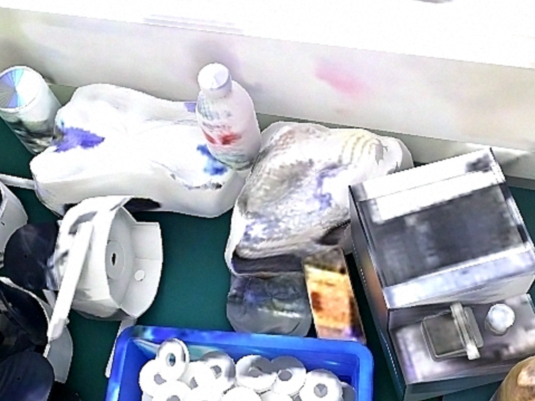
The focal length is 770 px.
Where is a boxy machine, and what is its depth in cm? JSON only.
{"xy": [457, 245], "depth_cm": 66.3}
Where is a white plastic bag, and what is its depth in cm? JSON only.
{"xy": [305, 169], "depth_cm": 80.7}
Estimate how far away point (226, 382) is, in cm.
73.4
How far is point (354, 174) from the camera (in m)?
0.80
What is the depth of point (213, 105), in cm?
75.8
